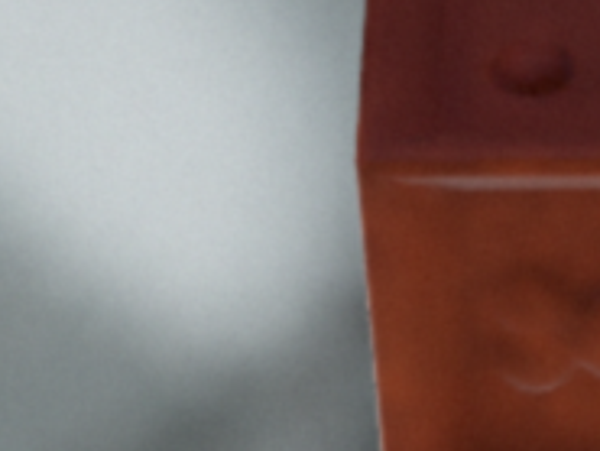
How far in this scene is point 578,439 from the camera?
0.420 metres

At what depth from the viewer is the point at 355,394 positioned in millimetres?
441

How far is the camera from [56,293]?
45.4 centimetres

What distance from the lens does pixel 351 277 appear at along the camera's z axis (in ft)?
1.484

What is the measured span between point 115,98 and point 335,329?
0.044m

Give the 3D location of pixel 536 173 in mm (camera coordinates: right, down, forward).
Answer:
(22, -5, 388)

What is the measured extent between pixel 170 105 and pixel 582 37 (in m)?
0.080

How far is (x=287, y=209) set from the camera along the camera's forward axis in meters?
0.460

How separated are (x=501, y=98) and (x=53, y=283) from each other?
0.074m

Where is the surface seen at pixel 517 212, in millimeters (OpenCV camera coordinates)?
(20, -1, 397)

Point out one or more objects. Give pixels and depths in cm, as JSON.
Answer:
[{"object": "orange cube", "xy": [569, 34], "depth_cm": 40.4}]

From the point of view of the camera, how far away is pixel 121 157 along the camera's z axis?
0.468 metres

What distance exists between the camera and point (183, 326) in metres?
0.449

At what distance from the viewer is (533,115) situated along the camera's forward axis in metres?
0.397
